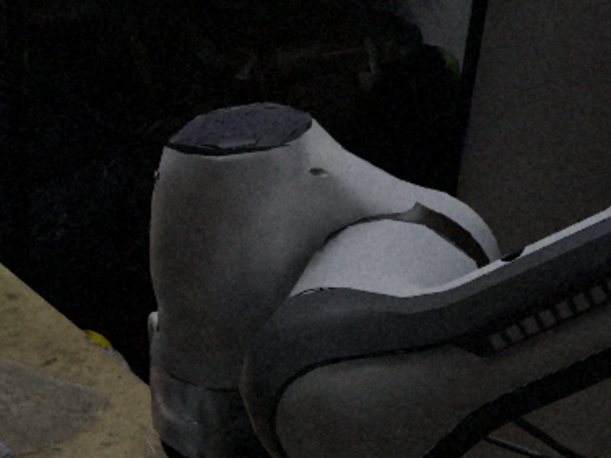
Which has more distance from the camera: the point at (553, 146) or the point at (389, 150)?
the point at (553, 146)
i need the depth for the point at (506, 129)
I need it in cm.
~245 centimetres
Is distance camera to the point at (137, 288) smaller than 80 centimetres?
no
